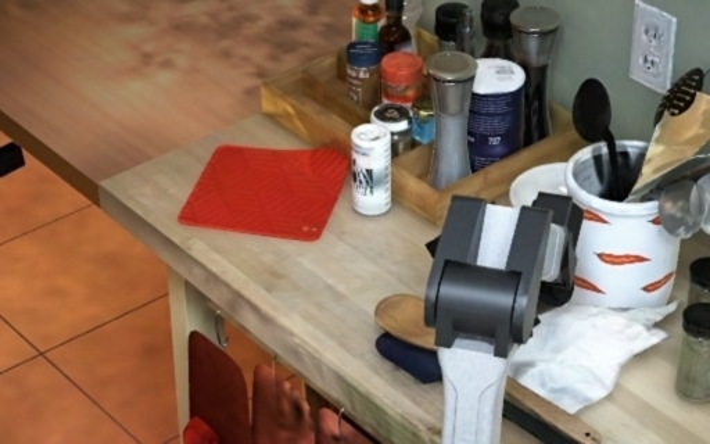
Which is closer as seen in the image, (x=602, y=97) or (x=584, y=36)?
(x=602, y=97)

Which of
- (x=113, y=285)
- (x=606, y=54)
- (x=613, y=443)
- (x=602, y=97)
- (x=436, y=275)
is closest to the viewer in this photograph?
(x=436, y=275)

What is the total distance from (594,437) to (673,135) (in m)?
0.39

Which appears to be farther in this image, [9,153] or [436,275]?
[9,153]

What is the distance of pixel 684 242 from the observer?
2.42m

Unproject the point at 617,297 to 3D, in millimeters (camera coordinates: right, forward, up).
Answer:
(304, 2250, -87)

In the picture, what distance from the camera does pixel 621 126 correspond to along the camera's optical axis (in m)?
2.52

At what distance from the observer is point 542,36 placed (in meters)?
2.47

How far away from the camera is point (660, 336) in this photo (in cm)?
216.3

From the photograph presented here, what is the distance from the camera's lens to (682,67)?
93.88 inches

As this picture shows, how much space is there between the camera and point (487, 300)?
5.545 ft

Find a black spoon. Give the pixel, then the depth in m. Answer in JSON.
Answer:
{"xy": [594, 115], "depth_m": 2.348}

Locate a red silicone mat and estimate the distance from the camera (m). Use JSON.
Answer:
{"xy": [307, 200], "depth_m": 2.498}

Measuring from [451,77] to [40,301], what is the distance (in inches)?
66.66

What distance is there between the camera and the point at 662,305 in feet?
7.52

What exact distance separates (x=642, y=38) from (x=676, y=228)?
1.207ft

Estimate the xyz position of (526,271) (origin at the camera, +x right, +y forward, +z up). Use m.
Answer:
(0.149, 1.696, -0.043)

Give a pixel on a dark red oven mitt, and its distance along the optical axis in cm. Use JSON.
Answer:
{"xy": [225, 389], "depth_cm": 250.4}

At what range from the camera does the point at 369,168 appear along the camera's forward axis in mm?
2430

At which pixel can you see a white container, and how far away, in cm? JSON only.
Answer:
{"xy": [372, 149], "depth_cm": 241.3}

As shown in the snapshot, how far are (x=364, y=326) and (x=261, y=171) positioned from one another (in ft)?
1.16
